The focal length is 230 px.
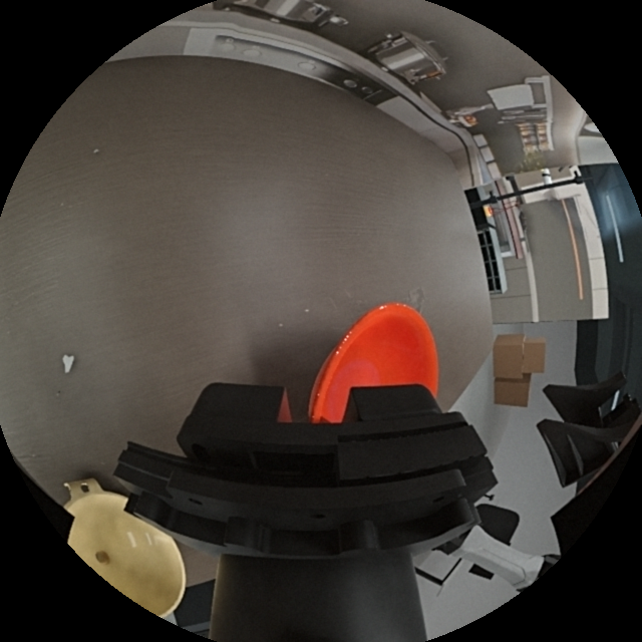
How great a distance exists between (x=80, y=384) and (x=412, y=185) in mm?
568

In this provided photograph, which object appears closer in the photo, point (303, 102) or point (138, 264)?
point (138, 264)

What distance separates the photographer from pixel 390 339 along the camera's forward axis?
0.222 metres

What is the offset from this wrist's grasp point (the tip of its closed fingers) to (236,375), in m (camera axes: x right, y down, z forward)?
(-0.068, -0.022, 0.038)

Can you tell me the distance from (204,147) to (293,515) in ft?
0.906

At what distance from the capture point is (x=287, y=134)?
0.226 m

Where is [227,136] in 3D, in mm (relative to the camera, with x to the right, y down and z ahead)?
(-102, -201, 183)

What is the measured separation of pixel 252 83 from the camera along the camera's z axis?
0.194 m

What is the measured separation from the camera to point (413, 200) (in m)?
0.380

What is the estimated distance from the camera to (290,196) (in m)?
0.228

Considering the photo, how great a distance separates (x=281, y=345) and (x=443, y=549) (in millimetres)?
478

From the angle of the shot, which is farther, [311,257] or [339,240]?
[339,240]

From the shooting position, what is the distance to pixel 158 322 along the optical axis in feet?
0.505

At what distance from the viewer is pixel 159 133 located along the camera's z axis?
0.140 meters

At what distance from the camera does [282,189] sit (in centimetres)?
22.2

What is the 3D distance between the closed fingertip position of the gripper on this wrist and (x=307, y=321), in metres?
0.108

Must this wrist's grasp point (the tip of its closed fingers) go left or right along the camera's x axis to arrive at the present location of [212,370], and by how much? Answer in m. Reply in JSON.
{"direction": "left", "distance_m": 0.086}

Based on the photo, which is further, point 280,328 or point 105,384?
point 280,328

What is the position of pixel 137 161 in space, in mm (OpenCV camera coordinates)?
(-172, -150, 132)

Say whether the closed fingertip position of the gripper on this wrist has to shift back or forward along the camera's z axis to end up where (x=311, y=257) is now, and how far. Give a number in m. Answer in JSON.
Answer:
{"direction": "forward", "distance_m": 0.088}

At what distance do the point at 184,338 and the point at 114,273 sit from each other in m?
0.082

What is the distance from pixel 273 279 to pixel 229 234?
0.060 meters

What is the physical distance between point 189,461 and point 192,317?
16.0 centimetres

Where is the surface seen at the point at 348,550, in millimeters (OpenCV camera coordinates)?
(4, 37, 24)

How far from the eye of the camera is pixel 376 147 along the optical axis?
1.083 ft
